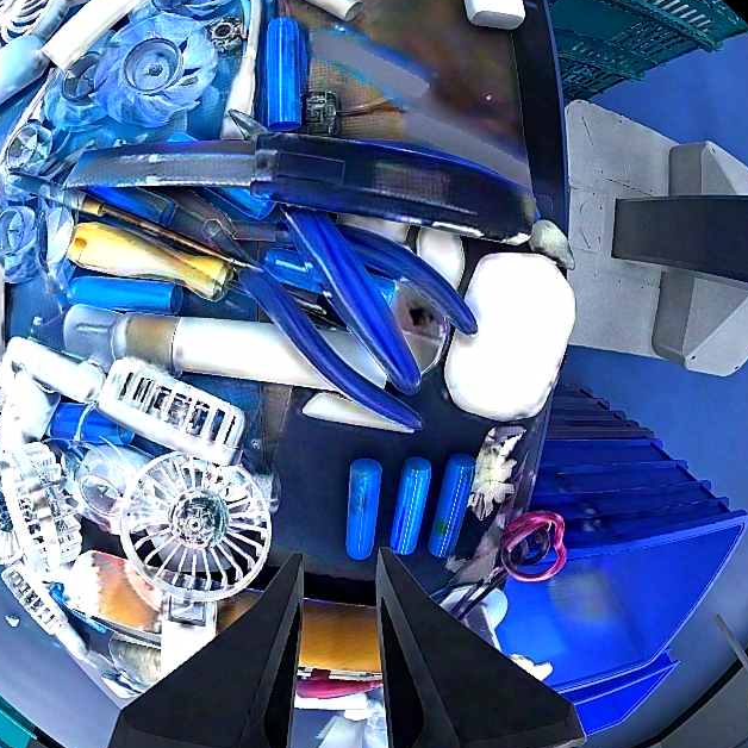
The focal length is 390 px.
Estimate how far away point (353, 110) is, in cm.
11.7
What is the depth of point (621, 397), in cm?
96.6
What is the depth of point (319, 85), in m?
0.114
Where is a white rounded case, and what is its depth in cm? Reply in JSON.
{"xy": [487, 381], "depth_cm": 15.7}
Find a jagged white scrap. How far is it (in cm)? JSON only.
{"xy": [491, 461], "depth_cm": 17.8}
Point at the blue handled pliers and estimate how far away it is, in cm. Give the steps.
Position in the image: (359, 288)
Endpoints: (332, 307), (373, 280)
Size in the image = sqrt((373 - 332)^2 + (307 - 280)^2) = 49 px
Physical size: about 1.7 cm
Depth = focal length * physical size / size in the image = 390 * 1.7 / 49 = 13.5 cm
